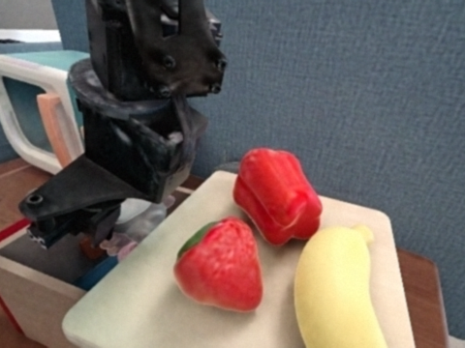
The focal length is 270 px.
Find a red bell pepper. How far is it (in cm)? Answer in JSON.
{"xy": [277, 218], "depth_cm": 14.5}
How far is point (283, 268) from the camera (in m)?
0.149
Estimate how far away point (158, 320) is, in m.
0.117
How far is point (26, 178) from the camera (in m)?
0.360
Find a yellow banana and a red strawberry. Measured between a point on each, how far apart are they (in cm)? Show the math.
Yellow banana: pixel (343, 284), depth ≈ 10.7 cm
Red strawberry: pixel (213, 278), depth ≈ 10.4 cm
Offset in the image plane ≈ 5.2 cm
Depth offset = 10.7 - 10.4 = 0.3 cm
Total distance = √(offset in the image plane² + depth offset²) = √(5.2² + 0.3²) = 5.2 cm
